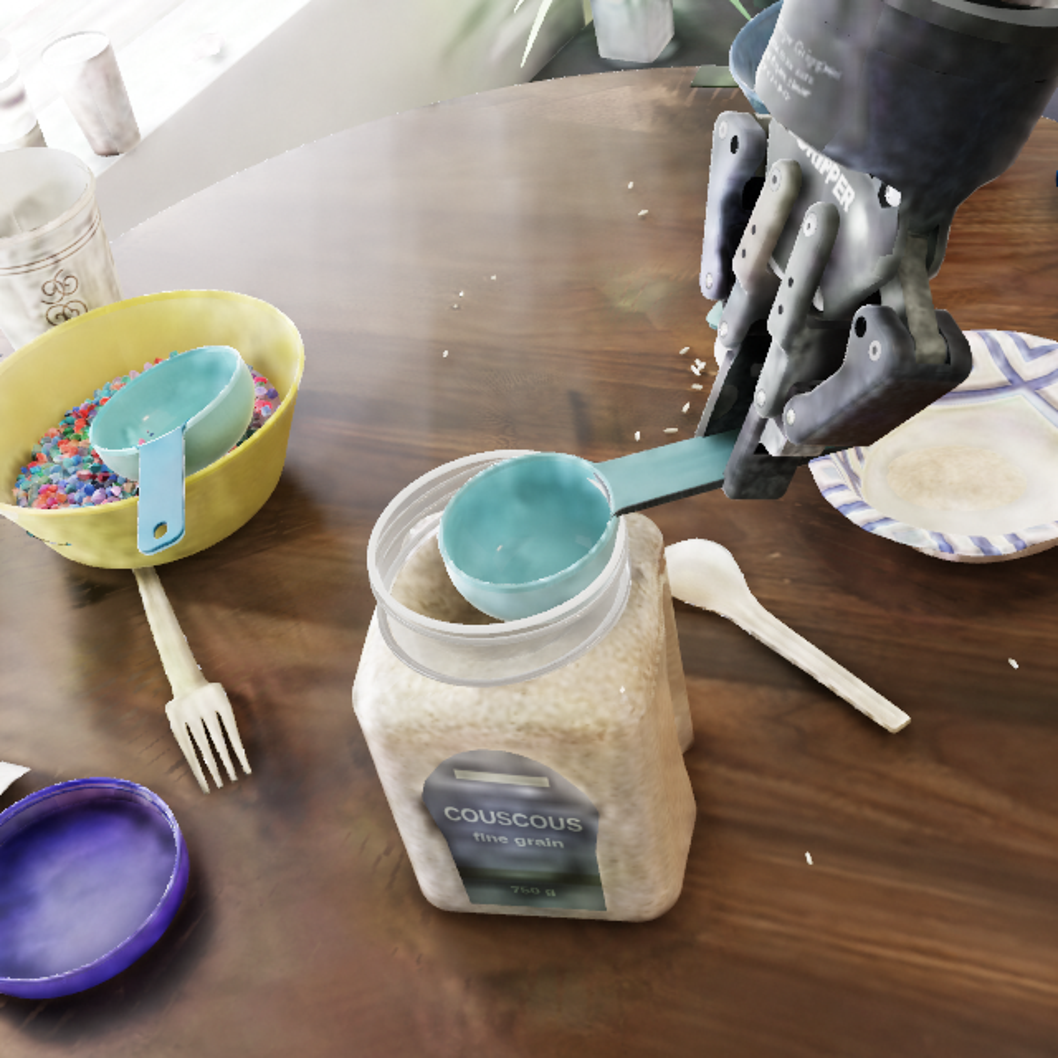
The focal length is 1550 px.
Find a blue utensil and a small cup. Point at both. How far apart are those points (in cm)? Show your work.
Blue utensil: at (195, 402), depth ≈ 78.0 cm
Small cup: at (98, 95), depth ≈ 145.2 cm
Difference across the image ≈ 41.6 cm
Depth difference = 145.2 − 78.0 = 67.2 cm
Distance = √(difference across the image² + depth difference²) = √(41.6² + 67.2²) = 79.0 cm
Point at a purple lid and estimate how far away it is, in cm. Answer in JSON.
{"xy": [83, 867], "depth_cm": 62.7}
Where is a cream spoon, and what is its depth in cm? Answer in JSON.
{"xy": [708, 572], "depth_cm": 68.9}
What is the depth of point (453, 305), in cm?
87.7
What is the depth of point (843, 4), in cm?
38.8
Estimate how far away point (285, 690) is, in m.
0.682
